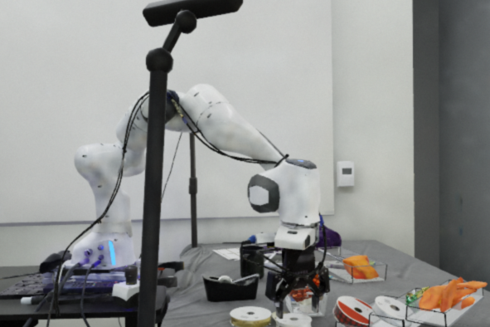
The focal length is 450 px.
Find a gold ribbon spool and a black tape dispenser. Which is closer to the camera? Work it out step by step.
Gold ribbon spool: pixel (240, 315), depth ≈ 106.0 cm
Black tape dispenser: pixel (217, 288), depth ≈ 123.5 cm
Compare the depths: 106.0 < 123.5
Closer: gold ribbon spool
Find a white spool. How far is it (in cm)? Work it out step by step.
Position in the image: (292, 319)
Opposite edges: (276, 323), (310, 323)
Span in pixels = 310 − 276 = 34 px
True span ≈ 7.8 cm
Distance = focal length × true span / span in pixels = 450 × 7.8 / 34 = 103.2 cm
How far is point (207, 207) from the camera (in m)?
2.188
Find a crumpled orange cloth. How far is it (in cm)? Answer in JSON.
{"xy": [451, 296], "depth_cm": 89.3}
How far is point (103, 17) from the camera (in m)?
2.156
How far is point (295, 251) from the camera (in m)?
0.957
